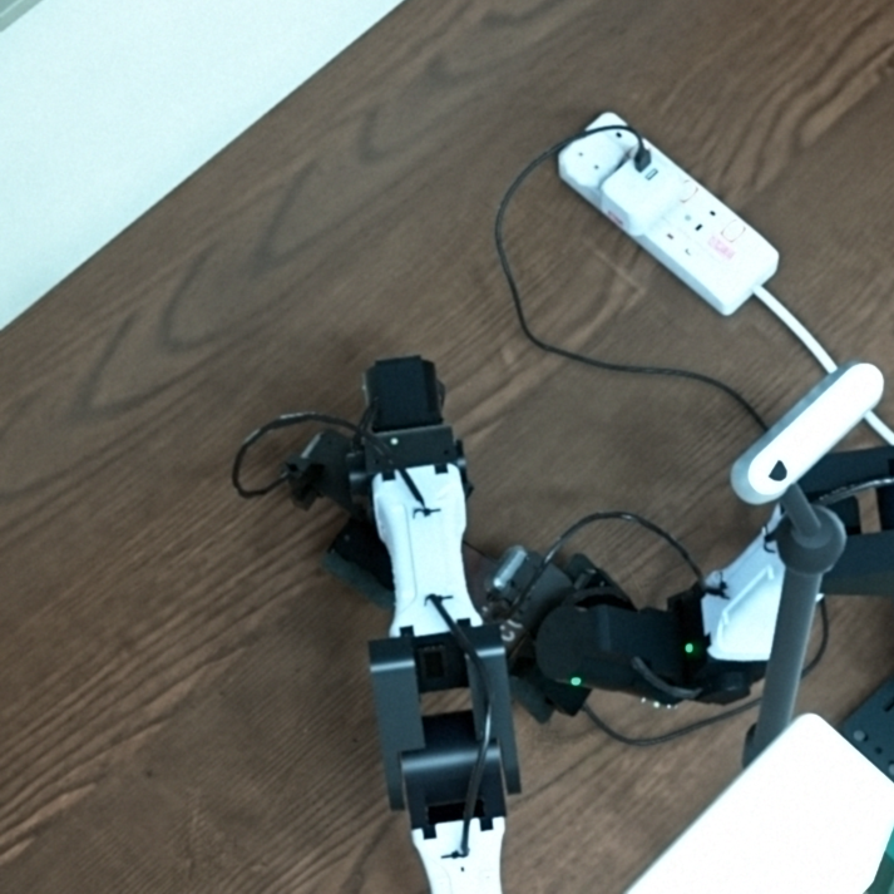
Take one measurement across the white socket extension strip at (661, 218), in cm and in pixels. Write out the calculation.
Actual size ~ 7.3 cm
Endpoints: (640, 244), (694, 180)
Apparent size = sqrt((694 - 640)**2 + (244 - 180)**2) = 84 px
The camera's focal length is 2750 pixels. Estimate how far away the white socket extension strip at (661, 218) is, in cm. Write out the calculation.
Depth = focal length * actual size / apparent size = 2750 * 7.3 / 84 = 239.0 cm
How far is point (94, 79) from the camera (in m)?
2.209
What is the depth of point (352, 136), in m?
2.459
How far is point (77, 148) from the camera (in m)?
2.262
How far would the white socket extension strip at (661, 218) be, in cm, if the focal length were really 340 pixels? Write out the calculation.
Depth = focal length * actual size / apparent size = 340 * 7.3 / 84 = 29.5 cm
